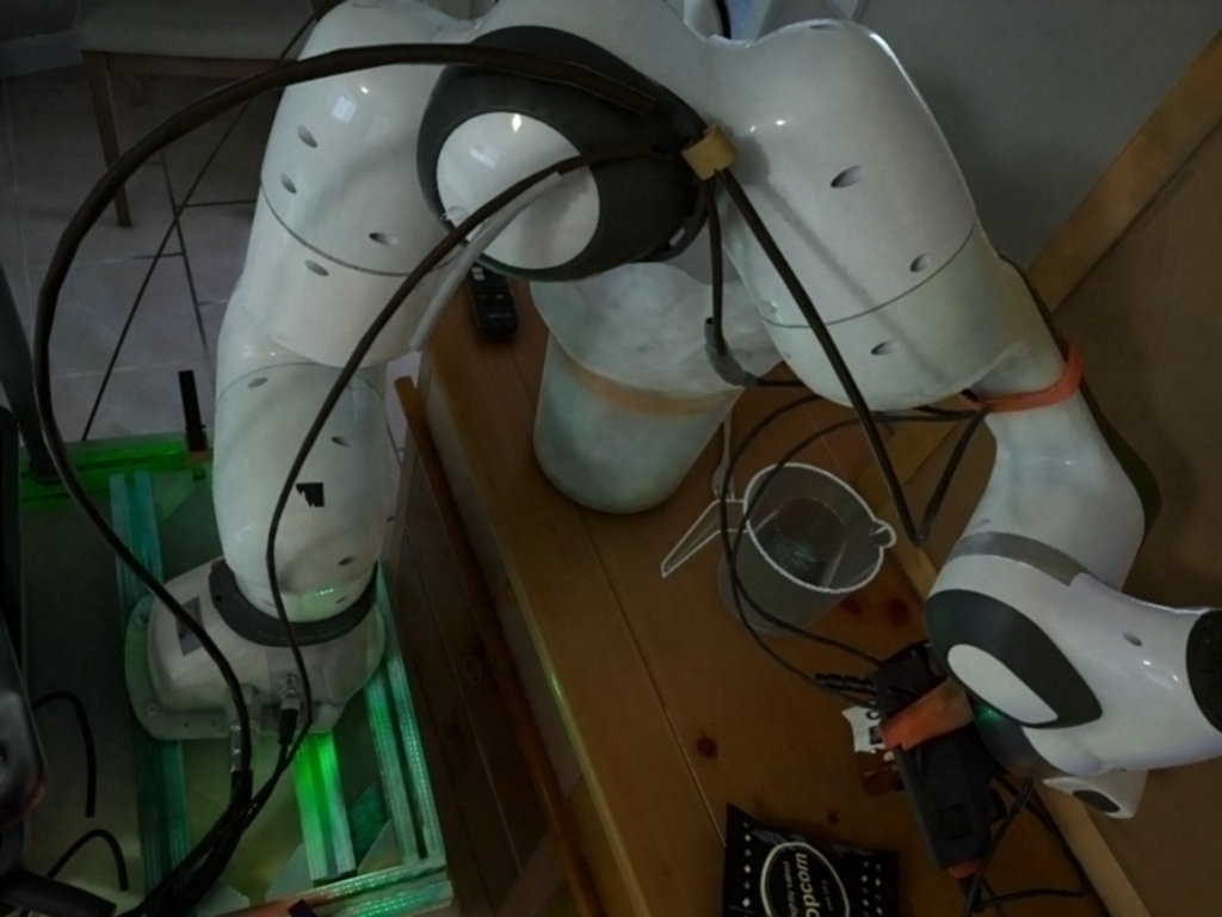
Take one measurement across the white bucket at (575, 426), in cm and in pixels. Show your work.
Physical size ~ 16.0 cm
Edges: (537, 408), (698, 456)
Size in pixels = sqrt((698 - 537)**2 + (456 - 408)**2) = 168 px
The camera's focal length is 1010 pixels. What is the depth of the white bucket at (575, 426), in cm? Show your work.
Distance = focal length * physical size / size in pixels = 1010 * 16.0 / 168 = 96.2 cm
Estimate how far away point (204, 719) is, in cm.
87.3
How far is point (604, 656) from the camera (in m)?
0.91
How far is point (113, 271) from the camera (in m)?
2.17
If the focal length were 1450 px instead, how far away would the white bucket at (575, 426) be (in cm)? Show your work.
Distance = focal length * physical size / size in pixels = 1450 * 16.0 / 168 = 138.1 cm
